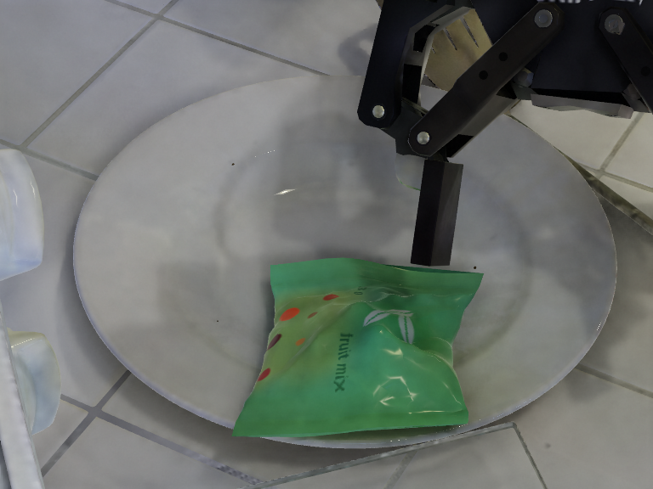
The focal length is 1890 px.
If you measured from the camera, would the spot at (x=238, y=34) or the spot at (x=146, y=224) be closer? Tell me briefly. The spot at (x=146, y=224), I think.
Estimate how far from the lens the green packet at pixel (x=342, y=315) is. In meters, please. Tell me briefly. 0.680 m from the camera.
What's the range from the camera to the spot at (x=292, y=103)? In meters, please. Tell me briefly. Maybe 0.803 m.
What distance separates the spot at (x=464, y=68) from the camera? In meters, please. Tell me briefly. Estimated at 0.837 m.
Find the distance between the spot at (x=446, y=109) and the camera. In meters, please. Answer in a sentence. It's 0.641 m away.
